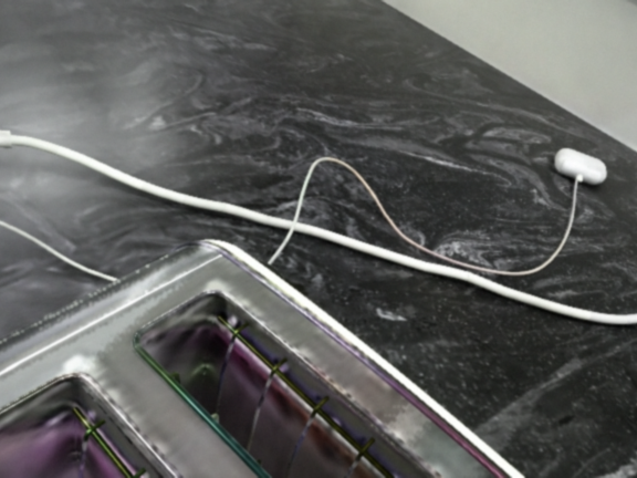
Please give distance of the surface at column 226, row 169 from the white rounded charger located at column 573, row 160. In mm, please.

411 millimetres

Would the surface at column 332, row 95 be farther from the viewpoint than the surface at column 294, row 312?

Yep

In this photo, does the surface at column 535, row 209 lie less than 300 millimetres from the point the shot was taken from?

Nope

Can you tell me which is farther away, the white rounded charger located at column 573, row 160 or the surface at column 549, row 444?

The white rounded charger located at column 573, row 160

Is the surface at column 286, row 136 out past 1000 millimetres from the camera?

Nope

